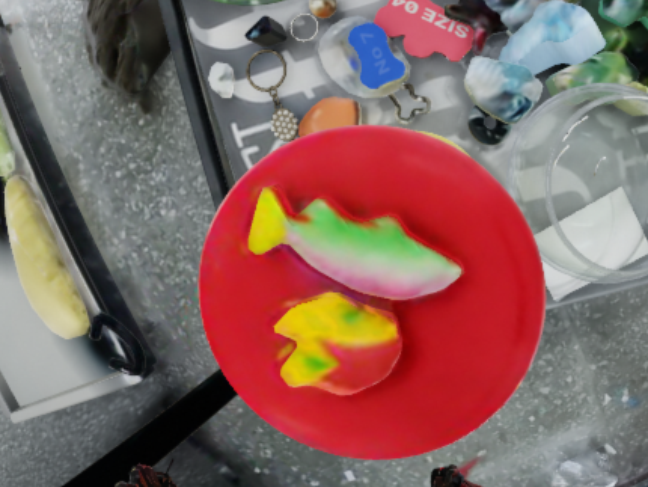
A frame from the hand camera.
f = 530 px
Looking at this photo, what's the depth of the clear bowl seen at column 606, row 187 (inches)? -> 9.7 inches.
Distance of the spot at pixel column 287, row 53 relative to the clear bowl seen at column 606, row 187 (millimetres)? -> 185 millimetres.
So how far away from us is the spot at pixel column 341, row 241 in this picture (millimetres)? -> 115 millimetres.
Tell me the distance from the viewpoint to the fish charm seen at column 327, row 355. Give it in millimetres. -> 122 millimetres.
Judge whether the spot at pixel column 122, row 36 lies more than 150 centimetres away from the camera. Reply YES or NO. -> NO.
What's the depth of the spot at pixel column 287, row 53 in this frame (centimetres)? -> 27.5 centimetres.
